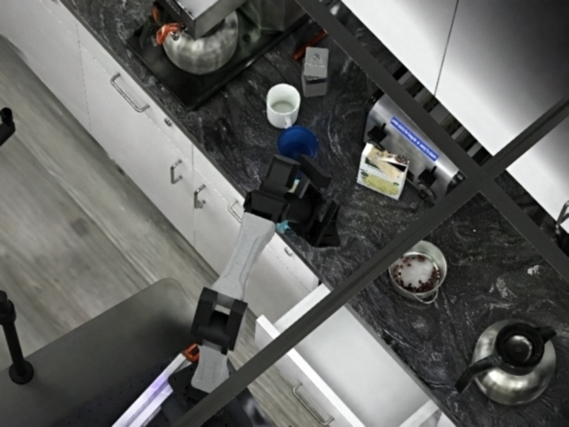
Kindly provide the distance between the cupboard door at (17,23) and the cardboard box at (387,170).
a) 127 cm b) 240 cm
a) 127 cm
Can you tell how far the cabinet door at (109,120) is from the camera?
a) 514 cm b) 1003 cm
a) 514 cm
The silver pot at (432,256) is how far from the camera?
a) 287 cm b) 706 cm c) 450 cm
c) 450 cm
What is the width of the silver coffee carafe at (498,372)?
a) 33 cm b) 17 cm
b) 17 cm
